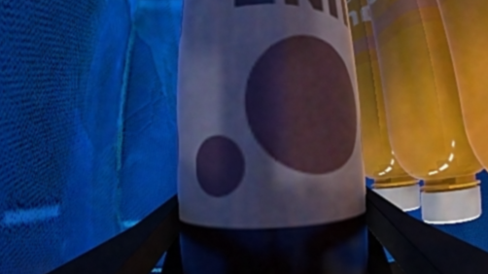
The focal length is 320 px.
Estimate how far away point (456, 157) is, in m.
0.154
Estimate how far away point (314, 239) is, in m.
0.078
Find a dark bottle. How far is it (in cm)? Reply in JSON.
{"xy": [291, 143], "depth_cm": 8.1}
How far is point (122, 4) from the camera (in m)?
0.252
